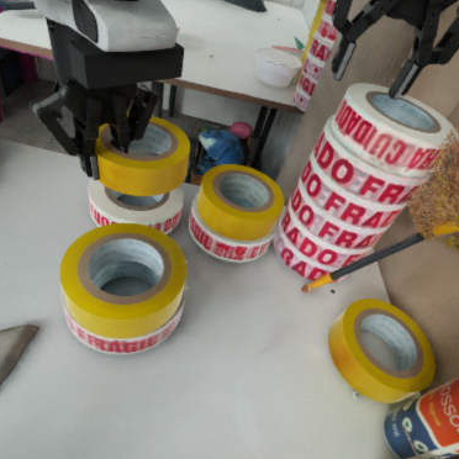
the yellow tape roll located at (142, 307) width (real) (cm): 12.2
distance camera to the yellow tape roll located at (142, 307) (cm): 32.4
